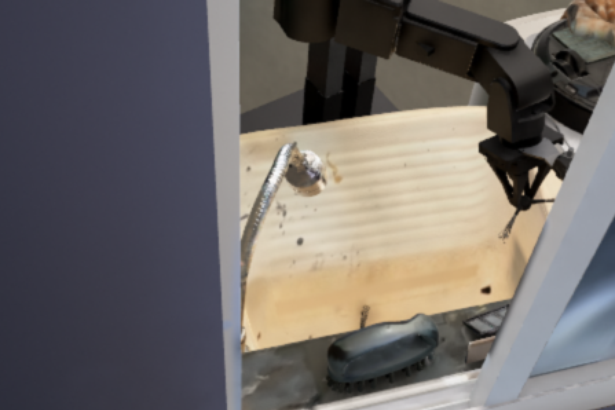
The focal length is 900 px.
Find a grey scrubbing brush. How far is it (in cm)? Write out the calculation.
Pixel: (413, 335)
Edges: (327, 372), (438, 335)
Apparent size = sqrt((438 - 327)**2 + (372 - 335)**2) = 117 px
Real size ~ 13.0 cm
Depth = focal length * real size / apparent size = 900 * 13.0 / 117 = 100.0 cm
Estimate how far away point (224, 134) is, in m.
0.484
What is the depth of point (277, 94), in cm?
283.8
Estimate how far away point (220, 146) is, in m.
0.491
